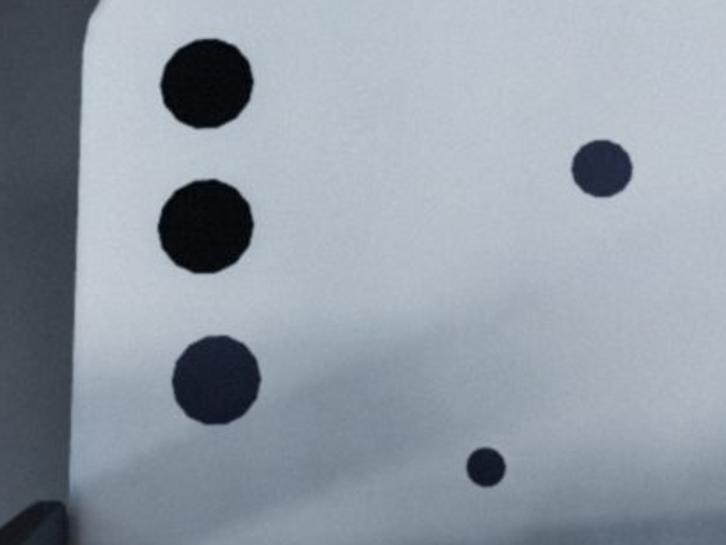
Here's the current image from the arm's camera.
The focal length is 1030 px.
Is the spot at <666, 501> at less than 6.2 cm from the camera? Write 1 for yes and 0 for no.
0
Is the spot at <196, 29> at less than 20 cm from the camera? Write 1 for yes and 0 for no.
1
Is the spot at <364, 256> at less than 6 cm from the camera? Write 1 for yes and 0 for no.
0
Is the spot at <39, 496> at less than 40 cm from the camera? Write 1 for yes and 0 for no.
1
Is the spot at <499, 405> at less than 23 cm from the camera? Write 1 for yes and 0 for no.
1
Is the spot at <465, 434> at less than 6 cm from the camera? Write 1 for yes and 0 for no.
0
